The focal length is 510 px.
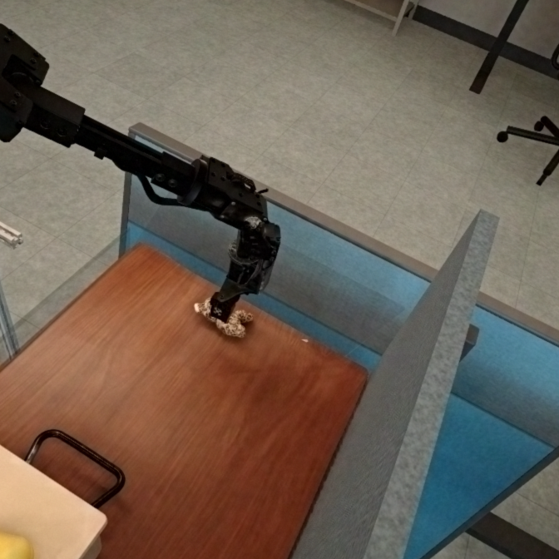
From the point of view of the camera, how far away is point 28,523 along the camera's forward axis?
0.415 metres

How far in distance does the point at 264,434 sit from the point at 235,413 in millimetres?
44

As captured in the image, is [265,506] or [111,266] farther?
[111,266]

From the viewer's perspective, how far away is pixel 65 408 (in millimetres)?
587

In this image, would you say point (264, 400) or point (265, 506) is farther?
point (264, 400)

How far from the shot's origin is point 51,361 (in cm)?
62.1

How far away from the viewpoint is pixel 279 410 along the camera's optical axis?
2.113 ft

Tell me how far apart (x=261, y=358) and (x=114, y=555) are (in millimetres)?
286

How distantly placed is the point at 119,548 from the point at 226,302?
0.916 ft

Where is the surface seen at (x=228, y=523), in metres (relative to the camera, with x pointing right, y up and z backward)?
(-0.055, -0.261, -0.544)

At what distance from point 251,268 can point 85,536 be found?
31.1 centimetres

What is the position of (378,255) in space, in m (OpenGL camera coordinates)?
(0.147, 0.035, -0.760)

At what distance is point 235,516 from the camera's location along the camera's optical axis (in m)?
0.550

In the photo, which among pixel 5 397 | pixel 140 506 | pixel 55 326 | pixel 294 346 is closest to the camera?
pixel 140 506

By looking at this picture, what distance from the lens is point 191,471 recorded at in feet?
1.875

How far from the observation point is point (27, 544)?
376 millimetres

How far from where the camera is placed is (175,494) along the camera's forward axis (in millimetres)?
551
